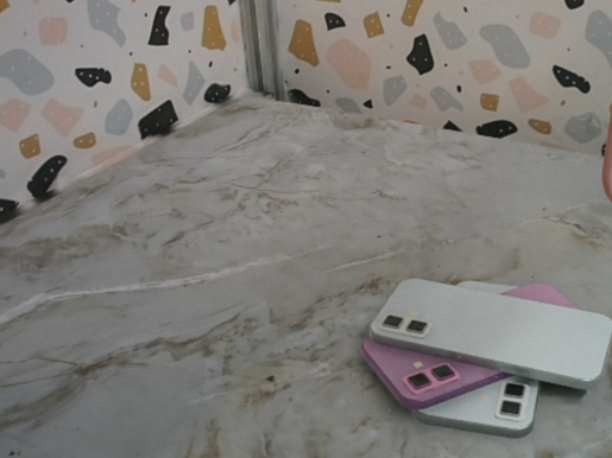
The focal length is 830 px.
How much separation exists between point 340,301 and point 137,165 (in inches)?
12.68

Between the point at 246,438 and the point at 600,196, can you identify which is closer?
the point at 246,438

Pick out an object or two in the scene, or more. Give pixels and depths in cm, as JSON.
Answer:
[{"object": "phone", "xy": [429, 318], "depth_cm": 52.9}]

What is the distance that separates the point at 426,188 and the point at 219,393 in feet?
1.010

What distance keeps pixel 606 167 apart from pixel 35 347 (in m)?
0.445

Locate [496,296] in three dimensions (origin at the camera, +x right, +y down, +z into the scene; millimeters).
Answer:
(127, 45, 545)

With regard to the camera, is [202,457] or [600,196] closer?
[202,457]

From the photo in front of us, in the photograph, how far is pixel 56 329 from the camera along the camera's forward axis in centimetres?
59.1

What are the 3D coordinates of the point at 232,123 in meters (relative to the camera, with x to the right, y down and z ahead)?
(-0.078, -0.113, 0.911)

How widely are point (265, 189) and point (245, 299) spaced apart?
0.583 ft

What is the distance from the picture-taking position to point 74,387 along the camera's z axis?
534mm

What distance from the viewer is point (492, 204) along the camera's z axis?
2.315ft

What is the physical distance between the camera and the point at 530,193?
0.718 m

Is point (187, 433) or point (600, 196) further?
point (600, 196)

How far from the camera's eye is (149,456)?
0.475m

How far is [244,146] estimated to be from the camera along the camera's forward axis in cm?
85.1

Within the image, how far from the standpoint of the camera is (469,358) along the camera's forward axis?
0.494m

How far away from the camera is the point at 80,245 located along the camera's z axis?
695 millimetres
